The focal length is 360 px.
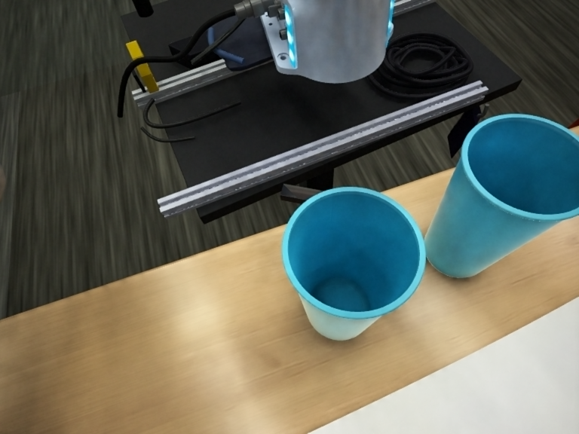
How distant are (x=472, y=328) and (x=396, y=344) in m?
0.065

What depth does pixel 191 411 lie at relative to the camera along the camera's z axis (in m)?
0.282

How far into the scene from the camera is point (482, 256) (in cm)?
26.0

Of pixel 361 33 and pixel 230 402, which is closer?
pixel 230 402

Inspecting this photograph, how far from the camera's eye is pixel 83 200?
1638 millimetres

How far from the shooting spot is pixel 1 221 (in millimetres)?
1618

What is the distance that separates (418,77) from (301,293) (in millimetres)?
575

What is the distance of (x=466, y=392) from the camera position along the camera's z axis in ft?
0.902

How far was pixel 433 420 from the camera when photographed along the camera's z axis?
0.267m

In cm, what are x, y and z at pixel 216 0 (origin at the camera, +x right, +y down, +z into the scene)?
(-16.4, -48.8, 81.3)

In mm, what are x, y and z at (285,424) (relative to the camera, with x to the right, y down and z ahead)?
(-3, 158, 274)

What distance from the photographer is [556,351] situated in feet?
0.931

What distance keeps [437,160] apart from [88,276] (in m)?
1.546

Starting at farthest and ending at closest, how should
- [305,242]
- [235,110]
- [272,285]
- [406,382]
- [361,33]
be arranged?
[235,110] → [361,33] → [272,285] → [406,382] → [305,242]

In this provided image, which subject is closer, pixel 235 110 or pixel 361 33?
pixel 361 33

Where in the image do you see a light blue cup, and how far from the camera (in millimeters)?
(346, 257), 285 millimeters

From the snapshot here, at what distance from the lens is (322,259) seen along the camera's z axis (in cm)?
28.2

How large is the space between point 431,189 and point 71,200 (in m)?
1.713
